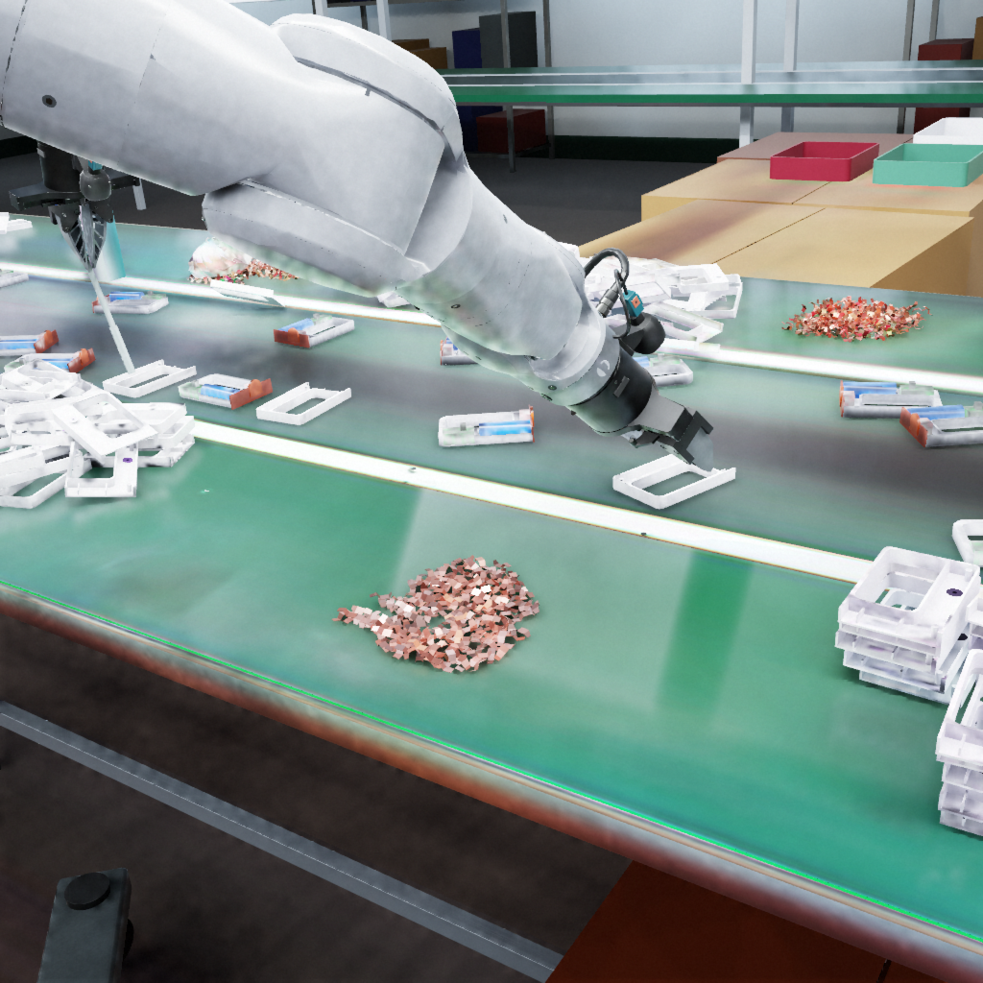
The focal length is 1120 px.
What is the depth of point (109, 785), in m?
1.86
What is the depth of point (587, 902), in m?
1.56
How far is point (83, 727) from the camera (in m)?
2.02
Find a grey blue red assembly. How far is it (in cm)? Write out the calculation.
Pixel: (851, 405)
Endpoints: (839, 399), (940, 400)
Size in pixels = sqrt((940 - 839)^2 + (400 - 399)^2) = 101 px
True size: about 10.1 cm
Distance from the camera = focal length * true size / size in pixels = 1120 * 10.1 / 101 = 112.0 cm
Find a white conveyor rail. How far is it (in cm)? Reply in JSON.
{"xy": [493, 494], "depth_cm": 103.2}
